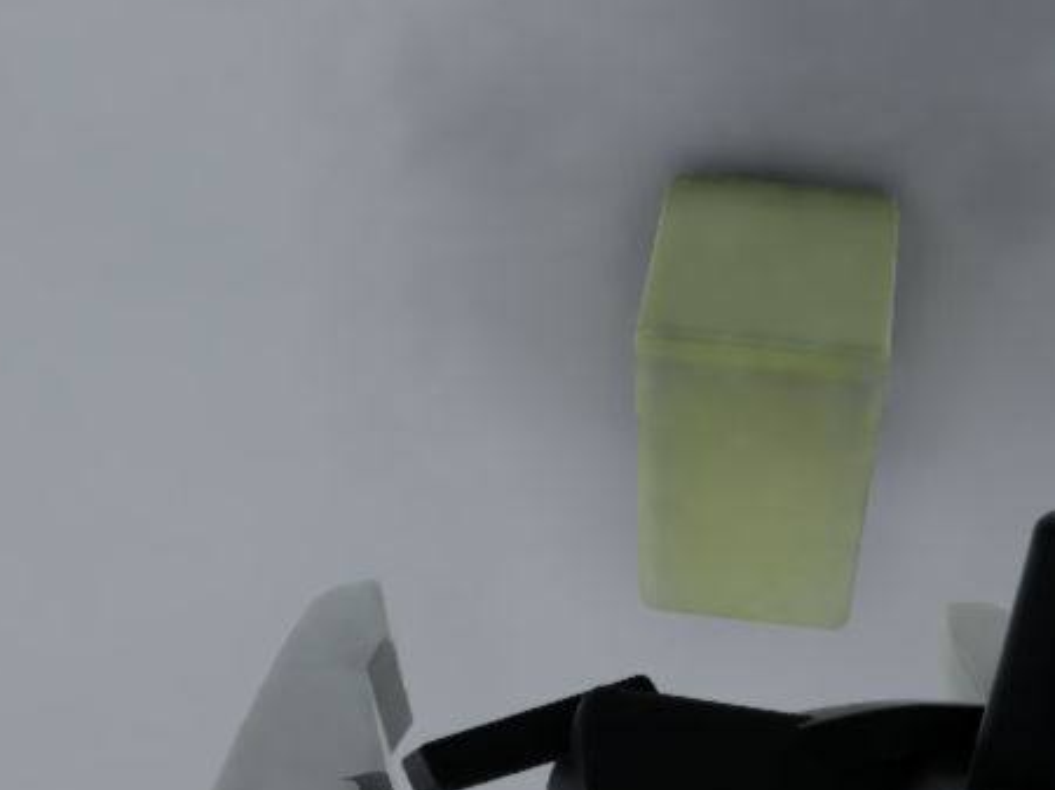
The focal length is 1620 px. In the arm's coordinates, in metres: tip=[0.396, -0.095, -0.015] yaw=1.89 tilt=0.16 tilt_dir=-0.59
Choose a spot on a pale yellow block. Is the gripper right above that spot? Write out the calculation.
Pale yellow block: pixel (779, 305)
Going straight down, the gripper lands at: (771, 417)
Offset right in the picture ≈ -0.001 m
Offset up in the picture ≈ 0.008 m
Picture right, in the arm's axes = (cos(yaw), sin(yaw)) = (cos(1.89), sin(1.89)) = (-0.314, 0.949)
Picture up, in the arm's axes = (-sin(yaw), cos(yaw)) = (-0.949, -0.314)
Move = offset right · picture right + offset up · picture up = -0.001 · (-0.314, 0.949) + 0.008 · (-0.949, -0.314) = (-0.007, -0.003) m
Goal = tip + move = (0.396, -0.095) + (-0.007, -0.003) = (0.389, -0.098) m
Distance to move = √((-0.007)² + (-0.003)²) = 0.008 m
Lined up (within 0.02 m)? 0.008 < 0.02, so yes
